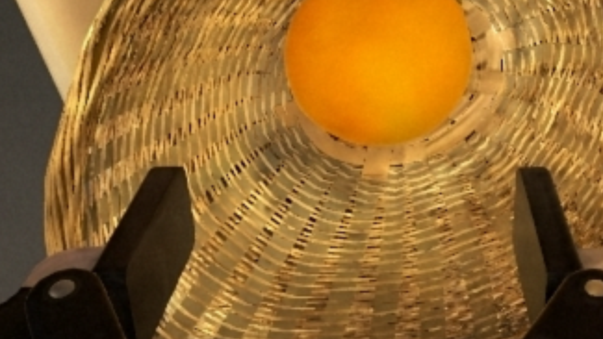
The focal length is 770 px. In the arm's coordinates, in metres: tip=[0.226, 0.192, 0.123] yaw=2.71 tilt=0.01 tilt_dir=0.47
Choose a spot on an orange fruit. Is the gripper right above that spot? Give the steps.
Orange fruit: at (383, 86)
Where the gripper would land: (365, 99)
Offset right in the picture ≈ 0.005 m
Offset up in the picture ≈ 0.004 m
Picture right, in the arm's axes = (cos(yaw), sin(yaw)) = (cos(2.71), sin(2.71)) = (-0.908, 0.418)
Picture up, in the arm's axes = (-sin(yaw), cos(yaw)) = (-0.418, -0.908)
Move = offset right · picture right + offset up · picture up = 0.005 · (-0.908, 0.418) + 0.004 · (-0.418, -0.908) = (-0.006, -0.002) m
Goal = tip + move = (0.226, 0.192) + (-0.006, -0.002) = (0.220, 0.190) m
Distance to move = √((-0.006)² + (-0.002)²) = 0.006 m
Lined up (within 0.02 m)? 0.006 < 0.02, so yes
